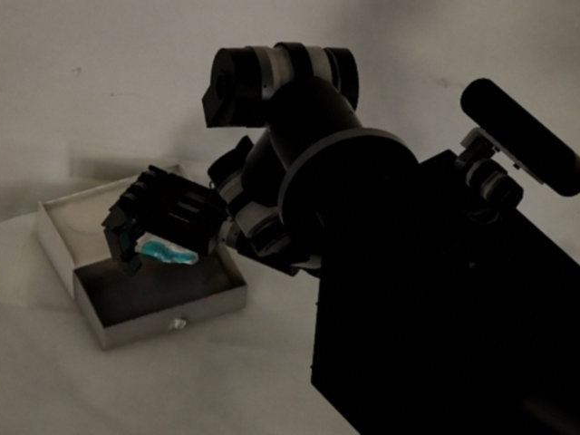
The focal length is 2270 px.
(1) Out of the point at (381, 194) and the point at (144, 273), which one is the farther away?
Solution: the point at (144, 273)
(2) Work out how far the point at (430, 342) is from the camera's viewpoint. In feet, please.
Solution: 7.6 ft
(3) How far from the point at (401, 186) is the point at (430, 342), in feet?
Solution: 0.6 ft
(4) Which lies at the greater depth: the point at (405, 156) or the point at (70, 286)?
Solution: the point at (70, 286)
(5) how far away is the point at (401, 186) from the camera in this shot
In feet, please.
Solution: 7.9 ft
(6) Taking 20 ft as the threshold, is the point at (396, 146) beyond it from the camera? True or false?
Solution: false
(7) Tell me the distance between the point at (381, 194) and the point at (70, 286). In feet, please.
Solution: 3.8 ft
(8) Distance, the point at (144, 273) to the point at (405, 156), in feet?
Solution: 3.5 ft
